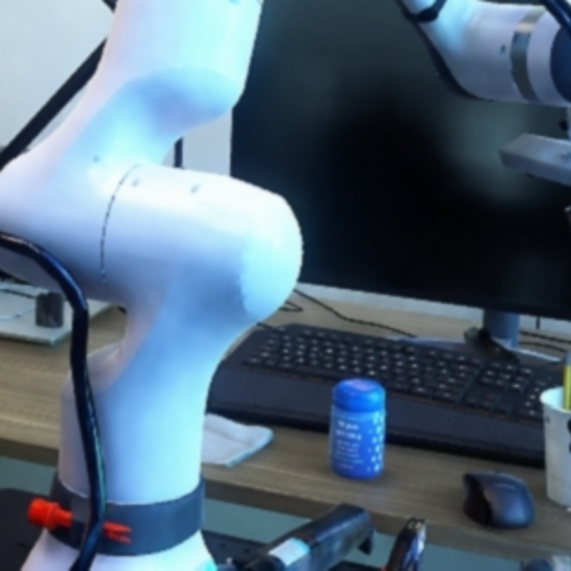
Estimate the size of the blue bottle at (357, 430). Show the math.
Physical size ~ 10.9 cm
Endpoints: (357, 379), (357, 480)
Size in pixels = 480 - 379 = 101 px
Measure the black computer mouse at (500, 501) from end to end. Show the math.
Physical size ~ 7.1 cm
Endpoints: (462, 501), (531, 501)
Size in pixels = 531 - 462 = 69 px
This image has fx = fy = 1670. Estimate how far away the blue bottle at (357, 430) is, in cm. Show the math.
Depth = focal length * physical size / size in pixels = 1670 * 10.9 / 101 = 180.2 cm
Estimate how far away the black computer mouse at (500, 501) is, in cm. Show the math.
Depth = focal length * physical size / size in pixels = 1670 * 7.1 / 69 = 171.8 cm
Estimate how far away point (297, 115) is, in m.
2.23
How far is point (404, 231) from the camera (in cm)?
218.2
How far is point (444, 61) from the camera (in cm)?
165.0
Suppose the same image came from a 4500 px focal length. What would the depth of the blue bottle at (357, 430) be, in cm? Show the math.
Depth = focal length * physical size / size in pixels = 4500 * 10.9 / 101 = 485.6 cm
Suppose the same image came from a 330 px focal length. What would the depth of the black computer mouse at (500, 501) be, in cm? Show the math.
Depth = focal length * physical size / size in pixels = 330 * 7.1 / 69 = 34.0 cm
